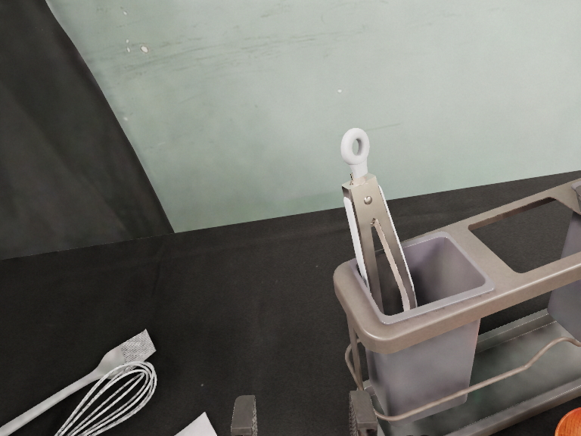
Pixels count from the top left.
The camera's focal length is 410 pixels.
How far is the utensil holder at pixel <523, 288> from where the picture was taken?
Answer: Approximately 209 mm
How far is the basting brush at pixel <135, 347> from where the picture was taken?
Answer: Approximately 420 mm
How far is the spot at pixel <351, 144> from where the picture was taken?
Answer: Approximately 196 mm
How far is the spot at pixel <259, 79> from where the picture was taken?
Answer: Approximately 730 mm
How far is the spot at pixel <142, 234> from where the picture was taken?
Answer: Approximately 895 mm
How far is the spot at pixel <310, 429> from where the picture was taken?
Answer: Approximately 331 mm
